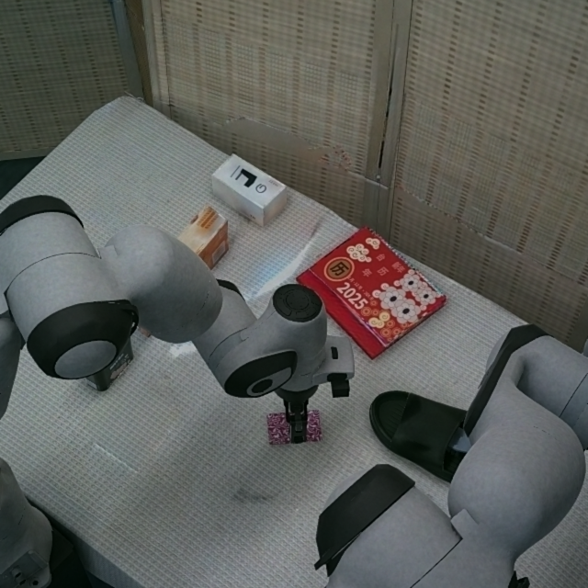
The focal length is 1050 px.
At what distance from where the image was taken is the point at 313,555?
1.632 meters

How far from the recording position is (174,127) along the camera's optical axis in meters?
2.141

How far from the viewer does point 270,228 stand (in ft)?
6.547

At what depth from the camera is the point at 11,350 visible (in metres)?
1.150

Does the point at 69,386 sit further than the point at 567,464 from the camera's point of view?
Yes

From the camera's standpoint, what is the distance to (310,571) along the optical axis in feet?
5.307

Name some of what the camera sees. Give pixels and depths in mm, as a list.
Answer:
- white box [243,196]: 1968 mm
- black slipper [395,424]: 1741 mm
- red calendar [356,288]: 1898 mm

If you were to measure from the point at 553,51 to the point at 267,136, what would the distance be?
68.5cm

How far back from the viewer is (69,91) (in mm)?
2819

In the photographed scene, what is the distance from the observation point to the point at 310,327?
1.443 m

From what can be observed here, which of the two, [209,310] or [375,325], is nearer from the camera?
[209,310]

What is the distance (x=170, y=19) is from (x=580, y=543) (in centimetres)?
119.6

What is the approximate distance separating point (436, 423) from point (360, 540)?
758mm

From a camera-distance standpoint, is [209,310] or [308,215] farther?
[308,215]

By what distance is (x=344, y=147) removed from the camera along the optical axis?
2112mm

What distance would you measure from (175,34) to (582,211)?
2.745 feet

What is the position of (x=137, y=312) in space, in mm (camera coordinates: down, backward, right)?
(20, -1140, -169)

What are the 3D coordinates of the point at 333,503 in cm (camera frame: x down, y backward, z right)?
(19.1, -96.3, 3.7)
